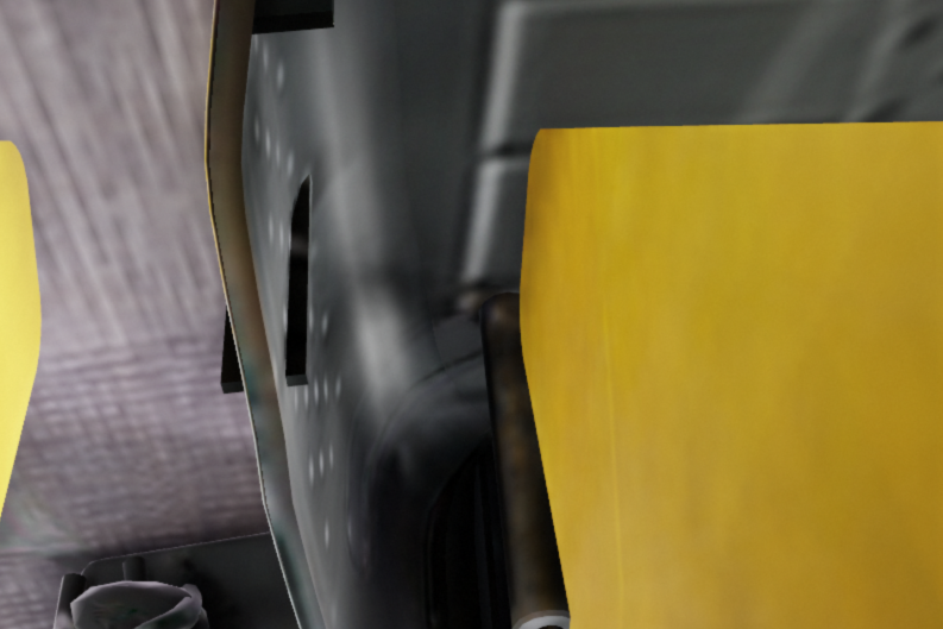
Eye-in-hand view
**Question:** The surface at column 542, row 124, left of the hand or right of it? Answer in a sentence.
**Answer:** The surface at column 542, row 124 lies to the gripper's right.

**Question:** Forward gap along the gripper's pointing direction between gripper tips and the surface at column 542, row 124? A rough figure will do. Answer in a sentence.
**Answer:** The along-axis distance from the fingertips to the surface at column 542, row 124 works out to 2 cm.

